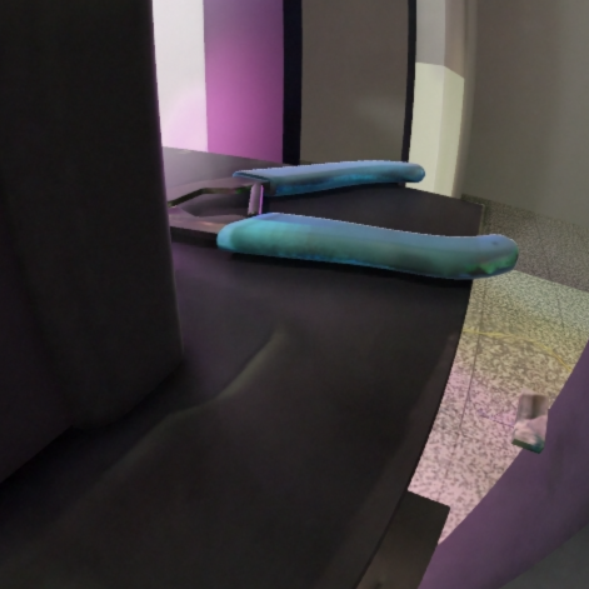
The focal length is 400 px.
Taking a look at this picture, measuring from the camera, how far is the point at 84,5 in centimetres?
3.1

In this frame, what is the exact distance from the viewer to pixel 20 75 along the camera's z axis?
0.029m

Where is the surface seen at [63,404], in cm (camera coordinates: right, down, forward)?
(-3.5, 1.8, 5.3)

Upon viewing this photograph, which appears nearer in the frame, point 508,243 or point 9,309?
point 9,309

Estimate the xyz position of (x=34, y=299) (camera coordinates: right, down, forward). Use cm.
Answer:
(-3.3, 0.1, 4.2)

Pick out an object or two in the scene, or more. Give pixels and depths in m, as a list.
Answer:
- blue handled wire stripper (365, 246): 0.103 m

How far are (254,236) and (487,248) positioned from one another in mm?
65

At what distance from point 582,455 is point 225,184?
0.237 m

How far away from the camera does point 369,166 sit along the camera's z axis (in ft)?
0.544

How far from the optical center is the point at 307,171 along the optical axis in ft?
0.508

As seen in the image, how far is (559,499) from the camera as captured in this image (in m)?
0.176

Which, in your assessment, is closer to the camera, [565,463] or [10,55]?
[10,55]

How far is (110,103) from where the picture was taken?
0.041 meters

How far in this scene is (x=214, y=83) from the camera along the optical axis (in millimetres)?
1201

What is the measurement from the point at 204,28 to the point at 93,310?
5.027 ft

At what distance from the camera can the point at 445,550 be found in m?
0.366

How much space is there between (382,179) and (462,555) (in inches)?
13.70

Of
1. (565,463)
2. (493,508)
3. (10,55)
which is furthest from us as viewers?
(493,508)
